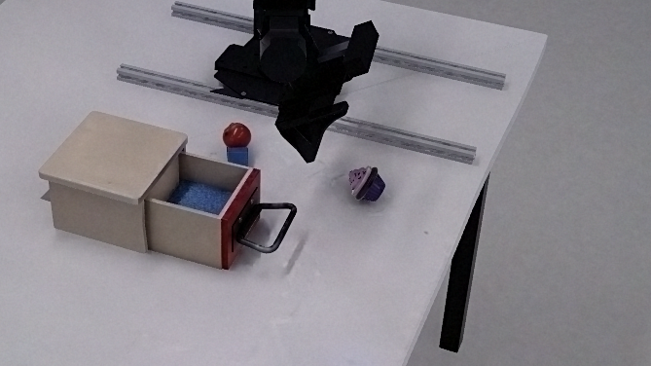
Query: Pixel [205, 51] vs the cupcake at [370, 180], which is nearer the lens?
Result: The cupcake at [370, 180]
Query: From where the camera stands, is pixel [37, 44] or the wooden drawer box at [104, 173] closer?
Result: The wooden drawer box at [104, 173]
Query: If I'm looking through this camera, how far away is pixel [421, 230]? A rough figure will do. Write numbers in words.
Result: One hundred seventy centimetres
Query: Let me know the depth of pixel [488, 163]. A rough figure will do. Write numbers in words.
Result: One hundred eighty-two centimetres
Query: Depth estimate for pixel [448, 79], please. A rough figure will do. Write numbers in words.
Result: One hundred ninety-nine centimetres
Query: how far away is pixel [127, 141] from the camera in this shot
A rough figure will do. Write numbers in words.
Result: One hundred sixty-five centimetres
